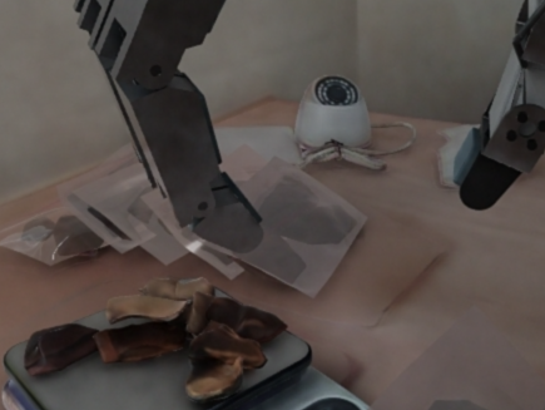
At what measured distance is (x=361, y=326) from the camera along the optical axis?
1.464 feet

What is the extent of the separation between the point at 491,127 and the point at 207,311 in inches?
8.37

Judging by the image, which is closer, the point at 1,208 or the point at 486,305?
the point at 486,305

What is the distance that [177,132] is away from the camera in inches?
9.24

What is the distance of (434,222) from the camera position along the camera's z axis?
1.938ft

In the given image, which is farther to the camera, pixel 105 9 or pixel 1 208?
pixel 1 208

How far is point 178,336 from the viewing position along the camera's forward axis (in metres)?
0.38

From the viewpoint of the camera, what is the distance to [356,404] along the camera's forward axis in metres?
0.36

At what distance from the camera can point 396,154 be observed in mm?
768

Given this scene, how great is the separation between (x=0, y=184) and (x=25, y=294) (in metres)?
0.21

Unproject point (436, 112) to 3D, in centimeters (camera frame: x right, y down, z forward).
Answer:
(29.4, -16.6, 119.2)

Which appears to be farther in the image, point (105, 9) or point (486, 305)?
point (486, 305)

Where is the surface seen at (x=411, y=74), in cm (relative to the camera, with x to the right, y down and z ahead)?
(25.0, -23.4, 119.3)

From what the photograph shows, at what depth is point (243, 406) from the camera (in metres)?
0.35

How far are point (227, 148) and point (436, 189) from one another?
0.25 metres

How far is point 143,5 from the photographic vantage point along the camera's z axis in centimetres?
20.7

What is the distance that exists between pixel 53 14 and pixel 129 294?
0.34 metres

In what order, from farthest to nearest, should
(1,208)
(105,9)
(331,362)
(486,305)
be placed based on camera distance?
(1,208) → (486,305) → (331,362) → (105,9)

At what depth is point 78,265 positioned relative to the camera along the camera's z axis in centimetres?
54.9

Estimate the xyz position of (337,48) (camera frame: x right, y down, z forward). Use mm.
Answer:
(114, -275, 1174)

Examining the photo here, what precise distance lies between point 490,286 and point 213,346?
0.729 ft

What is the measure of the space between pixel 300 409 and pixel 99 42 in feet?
0.70

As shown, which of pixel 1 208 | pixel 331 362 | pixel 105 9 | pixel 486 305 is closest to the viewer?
pixel 105 9
